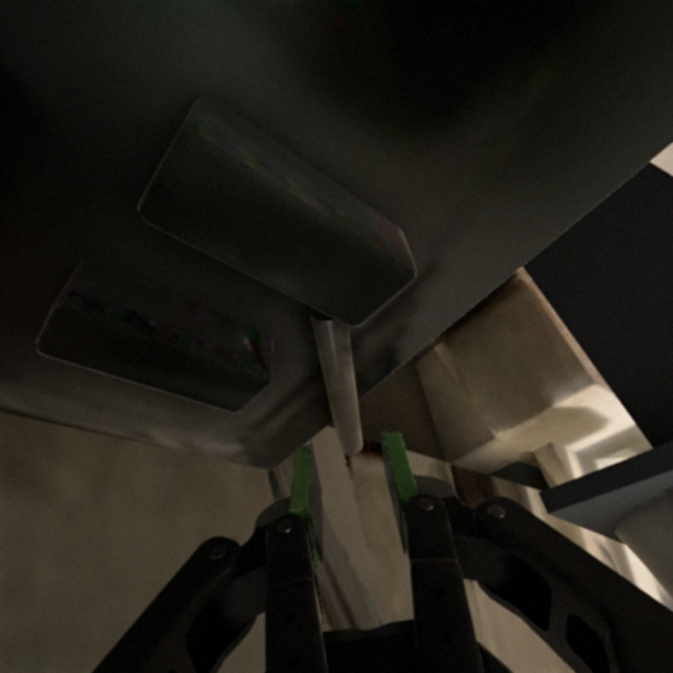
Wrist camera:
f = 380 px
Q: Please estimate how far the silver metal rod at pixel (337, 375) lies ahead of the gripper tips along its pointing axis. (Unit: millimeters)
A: Approximately 19 millimeters.
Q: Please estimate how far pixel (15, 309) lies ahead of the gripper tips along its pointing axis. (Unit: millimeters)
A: Approximately 10 millimeters.
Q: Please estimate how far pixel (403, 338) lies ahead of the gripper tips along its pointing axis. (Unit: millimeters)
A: Approximately 30 millimeters.
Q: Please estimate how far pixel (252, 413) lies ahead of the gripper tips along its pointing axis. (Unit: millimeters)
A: Approximately 51 millimeters.
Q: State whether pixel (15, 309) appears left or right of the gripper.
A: Confirmed: left.
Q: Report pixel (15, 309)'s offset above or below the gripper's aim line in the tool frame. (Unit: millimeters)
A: Go 63 millimeters up.
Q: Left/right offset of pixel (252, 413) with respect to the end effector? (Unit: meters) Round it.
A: Close to 0.05 meters to the left.
